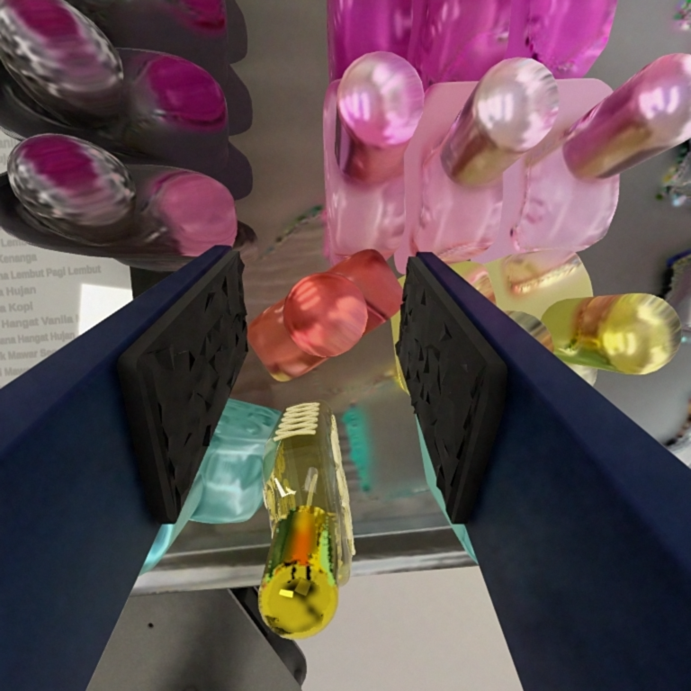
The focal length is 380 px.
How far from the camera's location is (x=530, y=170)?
0.459ft

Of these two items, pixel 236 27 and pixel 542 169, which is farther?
pixel 236 27

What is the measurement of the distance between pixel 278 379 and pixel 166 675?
0.991 metres

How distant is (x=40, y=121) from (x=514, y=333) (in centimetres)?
14.8

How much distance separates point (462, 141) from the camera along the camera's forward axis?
0.106 meters

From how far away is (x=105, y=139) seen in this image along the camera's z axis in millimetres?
123

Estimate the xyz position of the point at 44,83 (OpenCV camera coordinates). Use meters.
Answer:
(-0.076, -0.066, 0.097)

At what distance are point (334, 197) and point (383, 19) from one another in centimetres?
5.8

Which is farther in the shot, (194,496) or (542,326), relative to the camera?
(194,496)

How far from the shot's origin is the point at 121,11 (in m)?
0.115

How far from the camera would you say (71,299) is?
197 millimetres

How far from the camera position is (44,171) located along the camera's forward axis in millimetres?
90

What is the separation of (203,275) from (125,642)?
3.382ft

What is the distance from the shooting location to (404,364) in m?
0.085

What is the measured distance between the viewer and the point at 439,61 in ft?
0.433

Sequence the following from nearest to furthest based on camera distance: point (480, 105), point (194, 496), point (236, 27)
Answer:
point (480, 105)
point (194, 496)
point (236, 27)

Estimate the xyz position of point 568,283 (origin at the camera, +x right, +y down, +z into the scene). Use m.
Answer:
(0.075, -0.021, 0.130)
